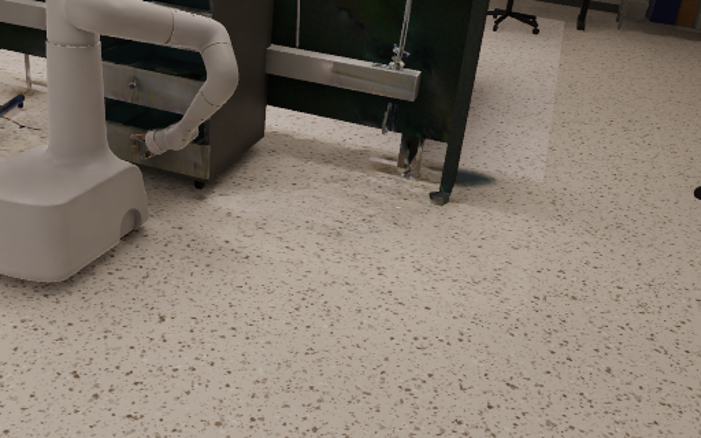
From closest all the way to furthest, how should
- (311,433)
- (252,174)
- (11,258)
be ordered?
1. (311,433)
2. (11,258)
3. (252,174)

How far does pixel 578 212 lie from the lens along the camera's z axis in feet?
10.34

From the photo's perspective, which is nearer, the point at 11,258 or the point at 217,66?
the point at 11,258

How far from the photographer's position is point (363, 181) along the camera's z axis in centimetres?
319.7

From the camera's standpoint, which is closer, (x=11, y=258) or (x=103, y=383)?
(x=103, y=383)

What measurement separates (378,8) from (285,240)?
1.07 metres

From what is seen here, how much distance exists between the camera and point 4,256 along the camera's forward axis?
2.16 m

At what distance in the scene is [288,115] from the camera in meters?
3.85

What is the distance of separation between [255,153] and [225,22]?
30.44 inches

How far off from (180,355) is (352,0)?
170.5 centimetres

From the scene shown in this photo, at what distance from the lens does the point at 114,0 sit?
2114 mm

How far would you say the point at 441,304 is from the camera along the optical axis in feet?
7.83

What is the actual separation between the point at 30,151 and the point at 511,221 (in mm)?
1795

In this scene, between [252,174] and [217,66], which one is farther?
[252,174]

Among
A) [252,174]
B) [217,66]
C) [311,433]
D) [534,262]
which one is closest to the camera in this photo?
[311,433]

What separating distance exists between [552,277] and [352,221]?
761 mm

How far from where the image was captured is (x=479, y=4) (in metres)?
2.76

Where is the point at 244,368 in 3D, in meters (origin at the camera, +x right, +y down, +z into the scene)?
(-0.282, 0.399, 1.991)

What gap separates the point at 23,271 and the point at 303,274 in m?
0.84

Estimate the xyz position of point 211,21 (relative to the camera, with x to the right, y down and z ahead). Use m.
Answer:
(-0.441, -0.628, 2.376)

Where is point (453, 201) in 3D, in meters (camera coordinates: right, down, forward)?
(0.430, -0.071, 3.111)

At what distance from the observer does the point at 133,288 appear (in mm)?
2275

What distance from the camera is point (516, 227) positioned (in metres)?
2.95
